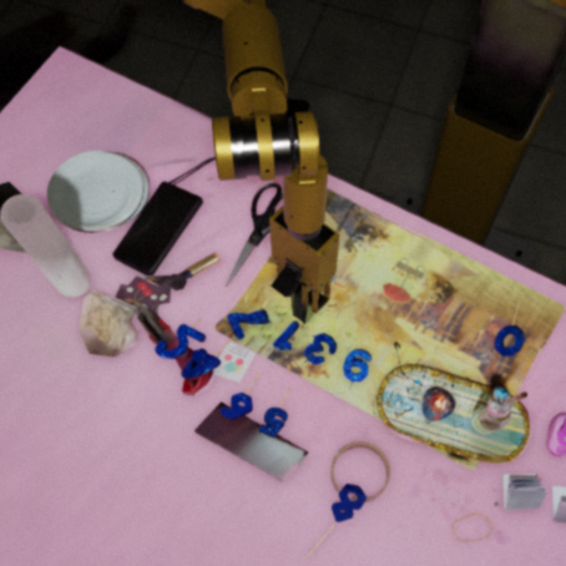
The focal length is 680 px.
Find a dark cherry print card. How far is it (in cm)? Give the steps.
Location: (151, 286)
Opposite edges: (115, 294), (170, 294)
Span in pixels = 170 − 115 = 55 px
Real span ≈ 8.8 cm
Distance = focal length × real span / span in pixels = 680 × 8.8 / 55 = 108.8 cm
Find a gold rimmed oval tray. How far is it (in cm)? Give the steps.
Location: (459, 435)
Opposite edges: (377, 391), (529, 436)
Span in pixels = √((529 − 377)² + (436 − 391)²) = 159 px
Real span ≈ 24.2 cm
Distance = focal length × real span / span in pixels = 680 × 24.2 / 159 = 103.5 cm
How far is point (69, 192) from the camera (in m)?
1.15
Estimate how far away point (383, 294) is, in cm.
112.6
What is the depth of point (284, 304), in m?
1.11
